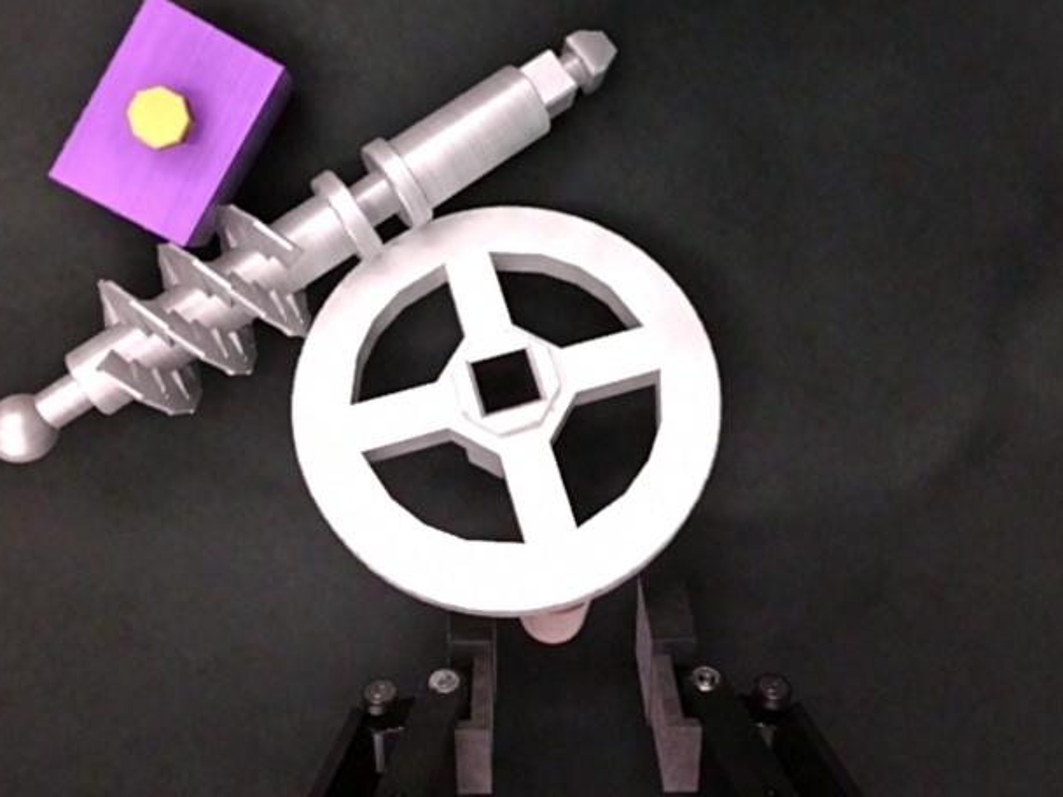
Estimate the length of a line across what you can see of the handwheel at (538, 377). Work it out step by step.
True span ≈ 7.1 cm
Endpoints: (358, 558), (654, 262)
Span in the image = sqrt((654 - 358)^2 + (558 - 262)^2) = 419 px
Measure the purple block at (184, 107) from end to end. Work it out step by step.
True span ≈ 3.4 cm
Endpoints: (124, 216), (226, 33)
Span in the image = sqrt((226 - 124)^2 + (216 - 33)^2) = 210 px
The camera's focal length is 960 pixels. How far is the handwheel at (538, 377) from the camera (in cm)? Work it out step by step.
Distance = focal length * true span / span in the image = 960 * 7.1 / 419 = 16.3 cm
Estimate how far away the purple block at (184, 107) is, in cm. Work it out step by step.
Distance = focal length * true span / span in the image = 960 * 3.4 / 210 = 15.5 cm
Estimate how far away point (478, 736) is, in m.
0.144
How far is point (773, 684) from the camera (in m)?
0.147
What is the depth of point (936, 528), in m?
0.202
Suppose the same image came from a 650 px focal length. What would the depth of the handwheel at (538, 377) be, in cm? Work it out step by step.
Distance = focal length * true span / span in the image = 650 * 7.1 / 419 = 11.0 cm
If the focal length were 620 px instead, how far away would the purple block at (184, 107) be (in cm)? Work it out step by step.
Distance = focal length * true span / span in the image = 620 * 3.4 / 210 = 10.0 cm
